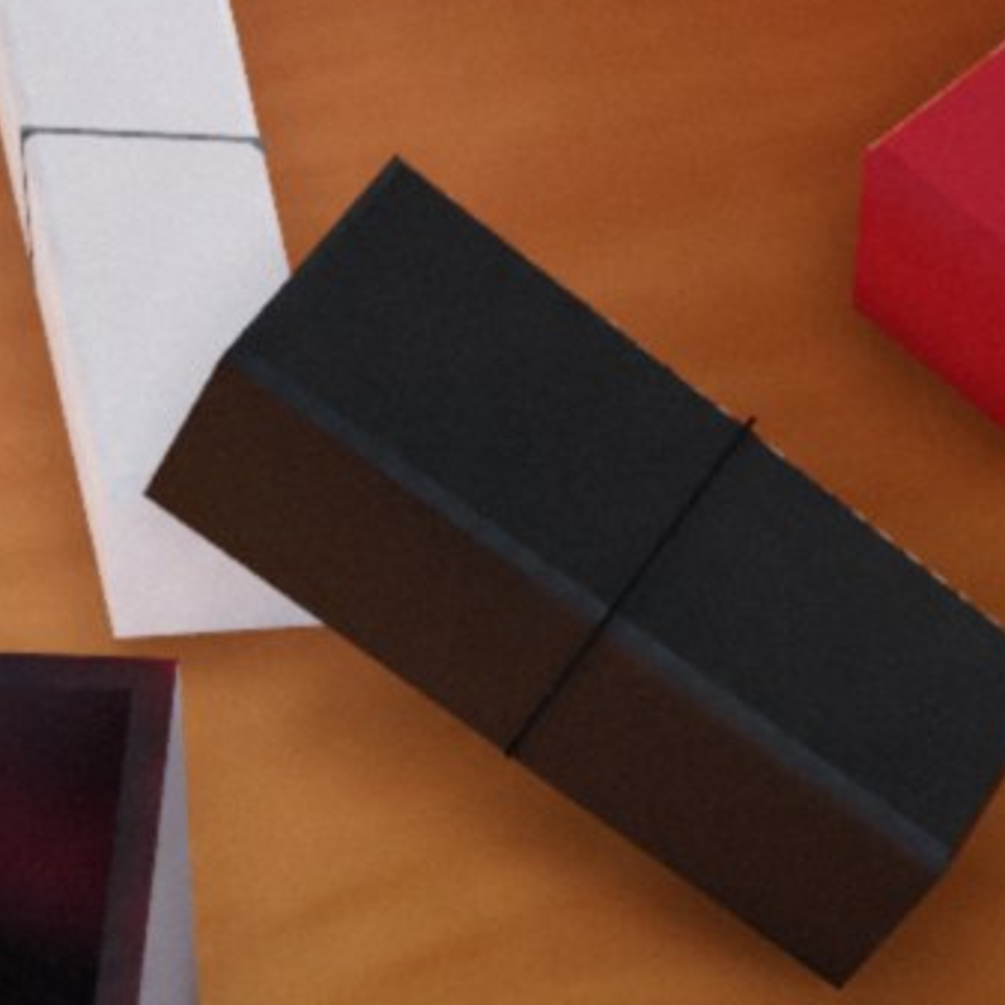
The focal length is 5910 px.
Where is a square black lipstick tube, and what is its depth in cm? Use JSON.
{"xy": [580, 568], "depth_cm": 44.4}
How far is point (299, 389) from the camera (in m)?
0.445
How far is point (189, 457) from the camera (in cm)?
45.7
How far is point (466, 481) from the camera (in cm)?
44.5
